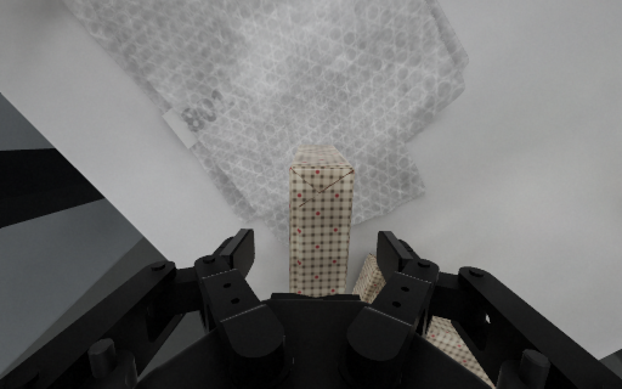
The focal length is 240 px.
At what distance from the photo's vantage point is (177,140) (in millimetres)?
223

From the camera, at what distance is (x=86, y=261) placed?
1.13 meters

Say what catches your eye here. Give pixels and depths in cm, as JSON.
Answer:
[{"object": "clear bubble wrap sheet", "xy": [248, 214], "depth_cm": 23.0}, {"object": "beige plaid box", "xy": [310, 213], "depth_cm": 11.7}]

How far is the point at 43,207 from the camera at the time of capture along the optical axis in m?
0.70

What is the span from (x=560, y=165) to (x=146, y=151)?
1.239ft

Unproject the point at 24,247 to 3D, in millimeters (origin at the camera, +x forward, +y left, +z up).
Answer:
(1123, 1323, -244)

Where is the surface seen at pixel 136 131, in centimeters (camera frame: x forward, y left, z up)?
(22.3, 16.0, 5.7)

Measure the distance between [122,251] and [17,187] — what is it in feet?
1.97

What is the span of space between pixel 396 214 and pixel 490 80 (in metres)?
0.14

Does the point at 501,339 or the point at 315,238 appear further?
the point at 315,238

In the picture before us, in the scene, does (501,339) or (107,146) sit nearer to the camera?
(501,339)

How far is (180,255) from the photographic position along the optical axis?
0.25 meters

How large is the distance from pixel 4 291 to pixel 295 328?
190.9 centimetres

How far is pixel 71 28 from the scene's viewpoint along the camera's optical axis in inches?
8.06

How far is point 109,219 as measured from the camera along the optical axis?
3.536ft

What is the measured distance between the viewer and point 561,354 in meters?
0.06

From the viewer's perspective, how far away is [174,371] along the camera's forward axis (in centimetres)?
5.6

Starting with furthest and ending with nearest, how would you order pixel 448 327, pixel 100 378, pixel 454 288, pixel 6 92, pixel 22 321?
pixel 22 321, pixel 6 92, pixel 448 327, pixel 454 288, pixel 100 378
